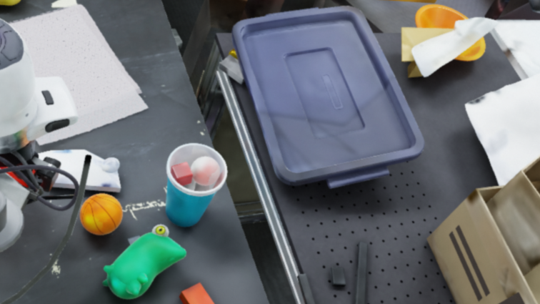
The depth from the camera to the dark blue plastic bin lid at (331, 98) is 1165 mm.
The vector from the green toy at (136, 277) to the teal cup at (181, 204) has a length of 135 mm.
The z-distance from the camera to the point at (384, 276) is 1046 mm.
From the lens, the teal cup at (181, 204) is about 1021 mm away.
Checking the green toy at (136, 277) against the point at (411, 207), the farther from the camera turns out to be the point at (411, 207).
